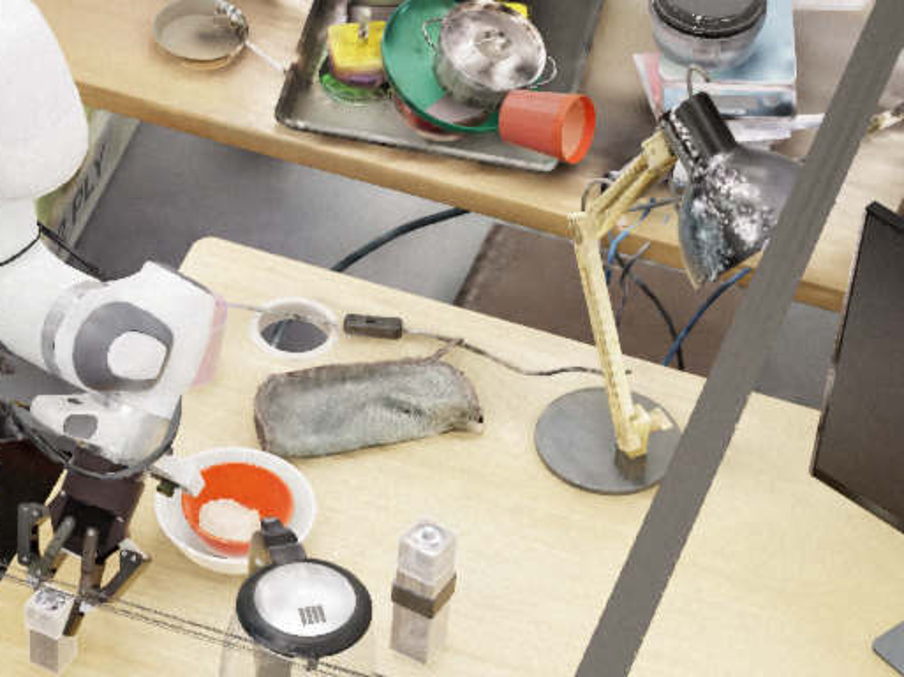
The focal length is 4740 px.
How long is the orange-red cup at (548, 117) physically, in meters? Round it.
0.1
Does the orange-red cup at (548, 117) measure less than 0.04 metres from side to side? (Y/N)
N
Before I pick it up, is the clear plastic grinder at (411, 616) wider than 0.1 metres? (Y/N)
N
